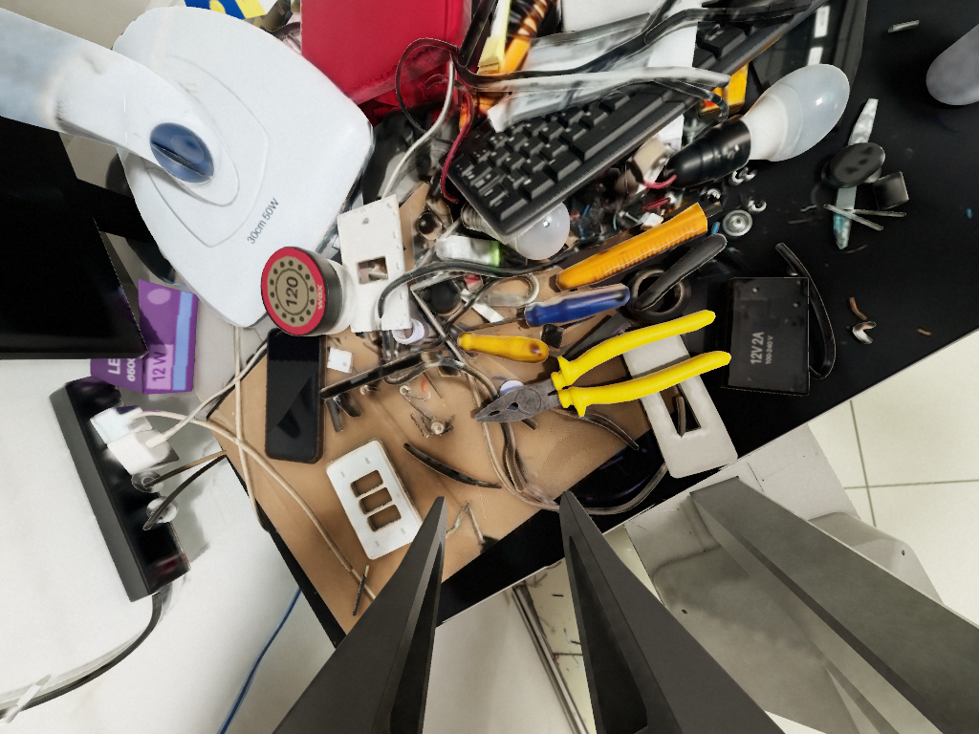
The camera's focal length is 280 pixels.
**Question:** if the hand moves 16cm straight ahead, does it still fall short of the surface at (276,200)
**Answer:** yes

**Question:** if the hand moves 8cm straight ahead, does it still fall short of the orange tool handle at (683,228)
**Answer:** yes

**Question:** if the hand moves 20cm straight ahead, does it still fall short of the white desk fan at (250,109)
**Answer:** yes

